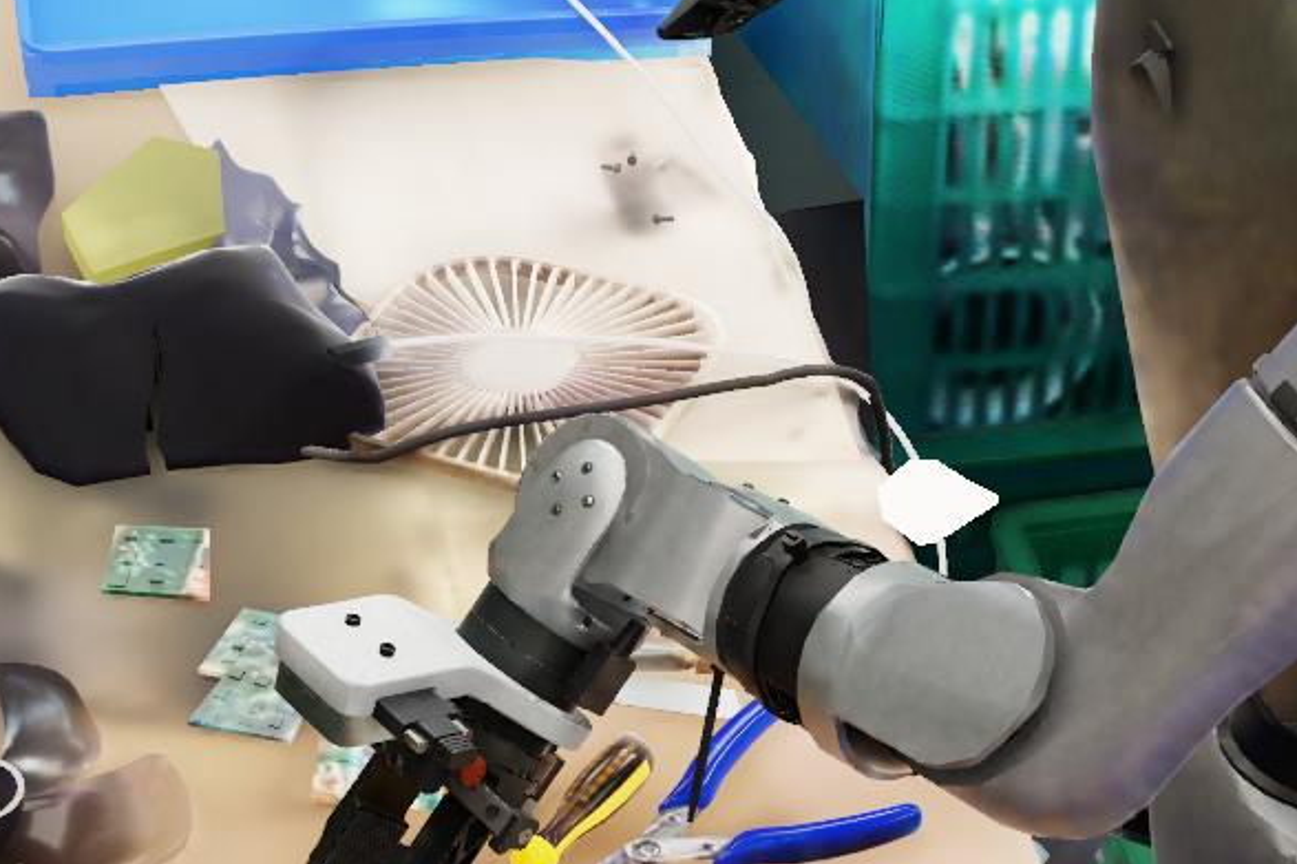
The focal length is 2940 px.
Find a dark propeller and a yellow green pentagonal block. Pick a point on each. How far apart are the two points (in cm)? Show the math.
Dark propeller: at (43, 730), depth ~ 108.3 cm
Yellow green pentagonal block: at (124, 206), depth ~ 135.2 cm
Gap in the image plane ~ 23.7 cm
Depth gap = 135.2 - 108.3 = 26.9 cm
Distance = sqrt(gap in the image plane**2 + depth gap**2) = sqrt(23.7**2 + 26.9**2) = 35.9 cm
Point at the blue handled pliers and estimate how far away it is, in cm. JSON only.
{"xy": [774, 847], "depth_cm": 104.3}
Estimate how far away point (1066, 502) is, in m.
1.725
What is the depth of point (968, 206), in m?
1.673
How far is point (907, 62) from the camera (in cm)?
160.9
